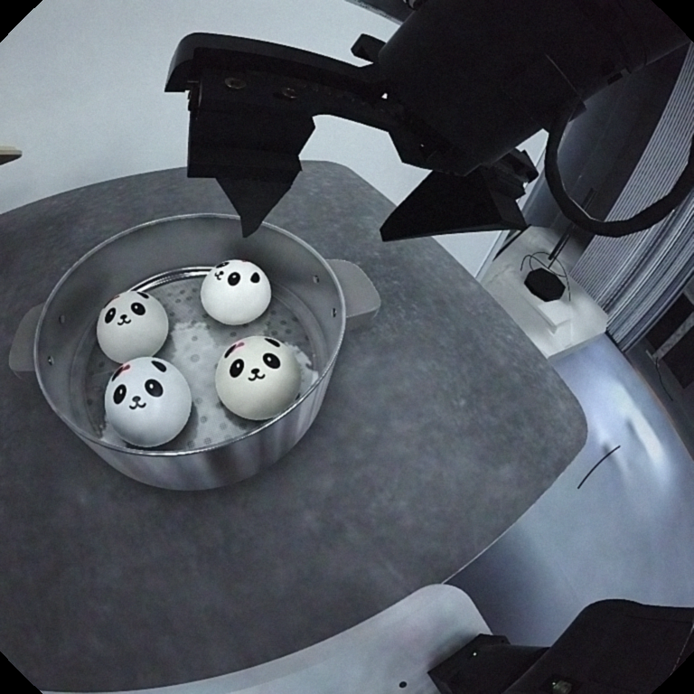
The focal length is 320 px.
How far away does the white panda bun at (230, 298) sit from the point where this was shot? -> Approximately 265 millimetres
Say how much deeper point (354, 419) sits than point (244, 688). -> Approximately 156 millimetres
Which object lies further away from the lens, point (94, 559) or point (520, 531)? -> Point (520, 531)
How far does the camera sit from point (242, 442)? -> Approximately 152 millimetres
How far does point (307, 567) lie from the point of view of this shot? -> Approximately 180 millimetres
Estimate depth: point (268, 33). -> Approximately 386 millimetres
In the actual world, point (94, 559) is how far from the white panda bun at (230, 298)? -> Approximately 243 millimetres
